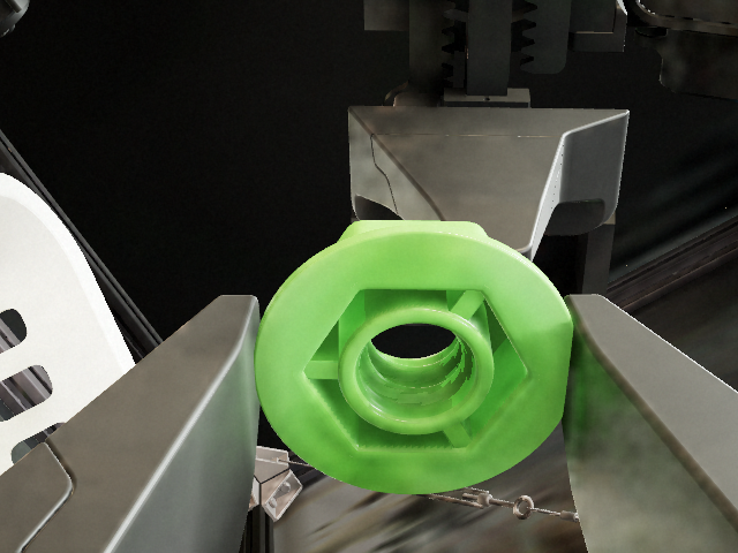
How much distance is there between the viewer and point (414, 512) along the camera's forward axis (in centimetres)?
68.9

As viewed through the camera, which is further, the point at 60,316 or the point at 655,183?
the point at 655,183

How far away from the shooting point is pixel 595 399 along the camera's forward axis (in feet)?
0.310

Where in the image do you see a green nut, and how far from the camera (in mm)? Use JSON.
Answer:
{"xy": [393, 438], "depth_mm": 113}

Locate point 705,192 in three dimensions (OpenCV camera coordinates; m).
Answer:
(0.245, -0.061, 0.736)

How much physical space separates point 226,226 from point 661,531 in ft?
2.087

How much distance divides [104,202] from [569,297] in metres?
0.629

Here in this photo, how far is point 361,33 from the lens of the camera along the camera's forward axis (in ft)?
2.210

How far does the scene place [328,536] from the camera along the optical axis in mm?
715

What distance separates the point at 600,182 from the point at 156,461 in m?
0.159

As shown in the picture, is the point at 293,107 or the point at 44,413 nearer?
the point at 44,413

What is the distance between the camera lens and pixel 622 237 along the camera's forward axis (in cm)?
74.4

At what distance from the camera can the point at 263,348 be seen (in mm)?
104

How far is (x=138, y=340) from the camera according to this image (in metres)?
0.714

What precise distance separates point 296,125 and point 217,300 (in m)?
0.585

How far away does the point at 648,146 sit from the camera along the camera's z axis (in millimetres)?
711

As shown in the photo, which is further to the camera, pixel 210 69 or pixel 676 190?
pixel 676 190

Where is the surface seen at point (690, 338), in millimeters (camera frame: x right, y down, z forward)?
(219, 42, 690)
